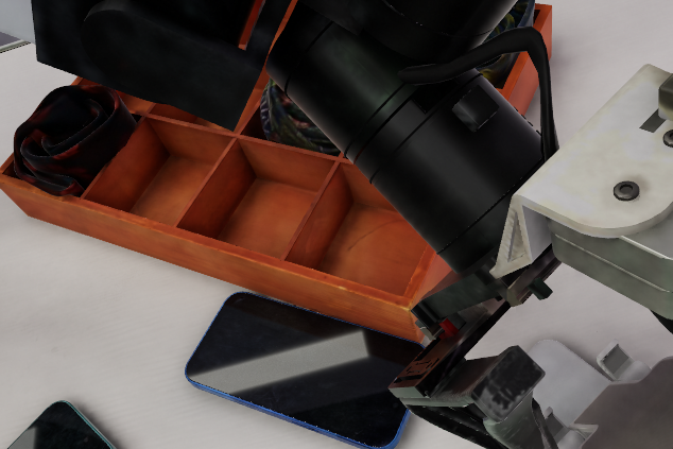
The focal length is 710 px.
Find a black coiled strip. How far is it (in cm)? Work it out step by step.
Location: (76, 121)
Endpoints: (37, 107), (103, 165)
Apparent size = √((103 - 37)² + (165 - 107)²) = 88 px
Real size ≈ 6.6 cm
Depth = focal length · real size / apparent size = 710 · 6.6 / 88 = 53.2 cm
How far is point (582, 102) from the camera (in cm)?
52.2
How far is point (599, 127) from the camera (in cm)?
17.9
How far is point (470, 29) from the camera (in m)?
0.215
